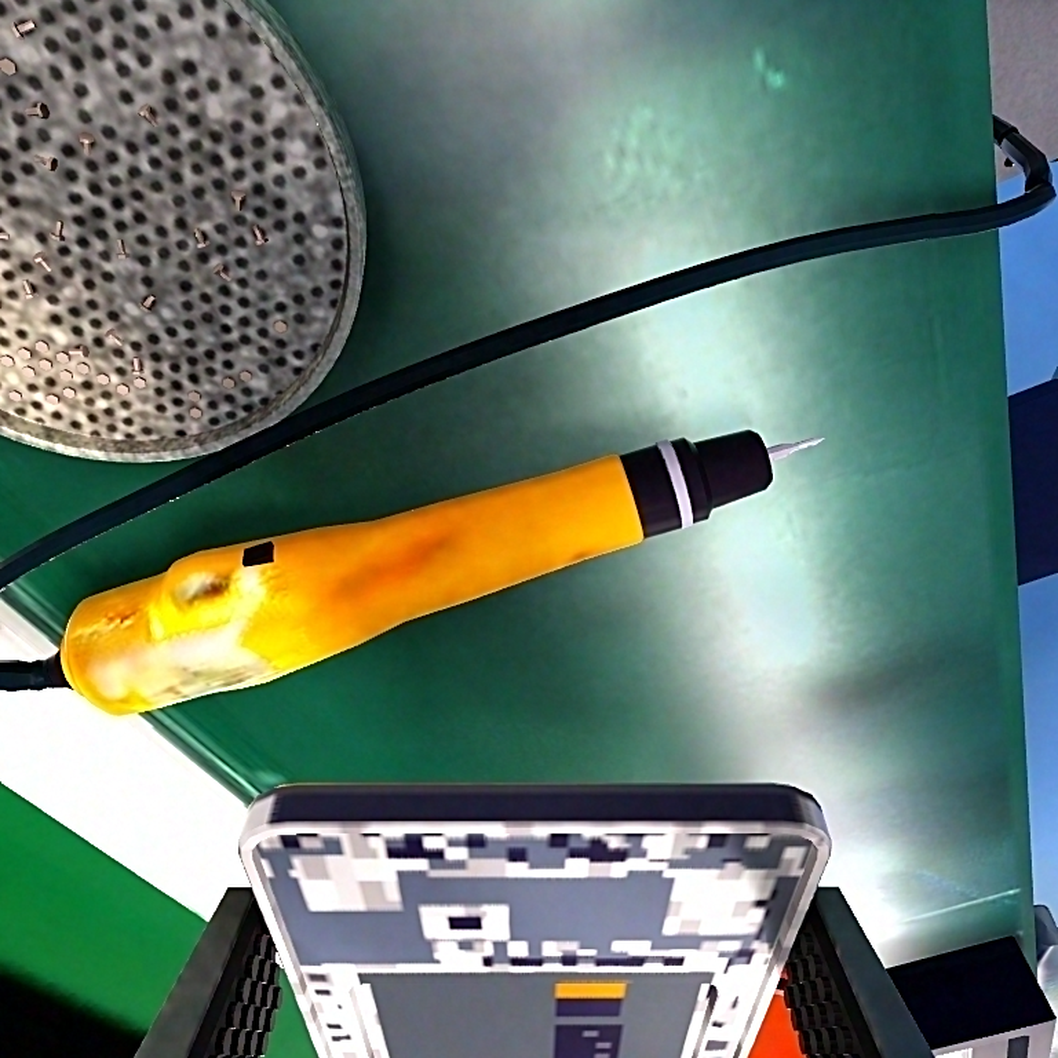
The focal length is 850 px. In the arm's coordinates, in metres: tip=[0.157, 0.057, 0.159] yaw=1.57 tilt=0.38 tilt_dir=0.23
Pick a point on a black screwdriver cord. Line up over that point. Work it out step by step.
Black screwdriver cord: pixel (482, 347)
Spot straight below the gripper: (487, 445)
Gap right in the image ≈ -0.002 m
Gap up in the image ≈ 0.048 m
Image right, in the arm's axes = (cos(yaw), sin(yaw)) = (cos(1.57), sin(1.57)) = (0.001, 1.000)
Image up, in the arm's axes = (-sin(yaw), cos(yaw)) = (-1.000, 0.001)
Move = gap right × image right + gap up × image up = -0.002 × (0.001, 1.000) + 0.048 × (-1.000, 0.001) = (-0.048, -0.002) m
Goal = tip + move = (0.157, 0.057) + (-0.048, -0.002) = (0.109, 0.055) m
Length of the move = √((-0.048)² + (-0.002)²) = 0.048 m
Lined up to begin with (within 0.02 m)? 0.048 ≥ 0.02, so no
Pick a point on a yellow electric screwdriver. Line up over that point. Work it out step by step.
Yellow electric screwdriver: pixel (252, 598)
Spot straight below the gripper: (487, 445)
Gap right in the image ≈ -0.067 m
Gap up in the image ≈ -0.024 m
Image right, in the arm's axes = (cos(yaw), sin(yaw)) = (cos(1.57), sin(1.57)) = (0.001, 1.000)
Image up, in the arm's axes = (-sin(yaw), cos(yaw)) = (-1.000, 0.001)
Move = gap right × image right + gap up × image up = -0.067 × (0.001, 1.000) + (-0.024) × (-1.000, 0.001) = (0.024, -0.067) m
Goal = tip + move = (0.157, 0.057) + (0.024, -0.067) = (0.181, -0.010) m
Length of the move = √(0.024² + (-0.067)²) = 0.071 m
Lined up to begin with (within 0.02 m)? 0.071 ≥ 0.02, so no
